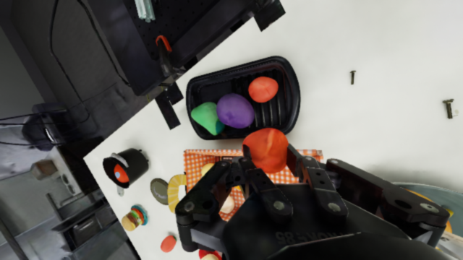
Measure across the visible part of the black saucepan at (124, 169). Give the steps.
True span ≈ 13.5 cm
Opposite edges: (110, 179), (144, 156)
Span in the image = sqrt((144 - 110)^2 + (179 - 156)^2) = 41 px
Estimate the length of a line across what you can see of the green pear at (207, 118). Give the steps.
True span ≈ 7.4 cm
Opposite edges: (201, 104), (214, 134)
Span in the image = sqrt((214 - 201)^2 + (134 - 104)^2) = 33 px
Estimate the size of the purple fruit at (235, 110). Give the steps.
True span ≈ 8.1 cm
Opposite edges: (217, 103), (254, 117)
Span in the image = sqrt((254 - 217)^2 + (117 - 103)^2) = 40 px
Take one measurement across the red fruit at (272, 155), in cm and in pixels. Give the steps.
True span ≈ 5.1 cm
Opposite edges: (258, 130), (281, 170)
Span in the image = sqrt((281 - 258)^2 + (170 - 130)^2) = 46 px
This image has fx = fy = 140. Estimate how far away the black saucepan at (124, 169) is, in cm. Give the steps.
Distance from the camera = focal length * true span / span in the image = 140 * 13.5 / 41 = 46.1 cm
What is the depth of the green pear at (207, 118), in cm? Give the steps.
Distance from the camera = focal length * true span / span in the image = 140 * 7.4 / 33 = 31.4 cm
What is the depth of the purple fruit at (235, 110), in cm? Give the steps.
Distance from the camera = focal length * true span / span in the image = 140 * 8.1 / 40 = 28.4 cm
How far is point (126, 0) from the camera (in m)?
0.361
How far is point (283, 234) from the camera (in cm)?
6.1
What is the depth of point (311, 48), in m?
0.253
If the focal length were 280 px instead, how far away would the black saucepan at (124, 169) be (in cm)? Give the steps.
Distance from the camera = focal length * true span / span in the image = 280 * 13.5 / 41 = 92.2 cm
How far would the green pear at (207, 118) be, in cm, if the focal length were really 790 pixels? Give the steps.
Distance from the camera = focal length * true span / span in the image = 790 * 7.4 / 33 = 177.2 cm
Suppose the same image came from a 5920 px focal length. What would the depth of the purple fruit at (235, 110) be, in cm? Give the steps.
Distance from the camera = focal length * true span / span in the image = 5920 * 8.1 / 40 = 1198.8 cm
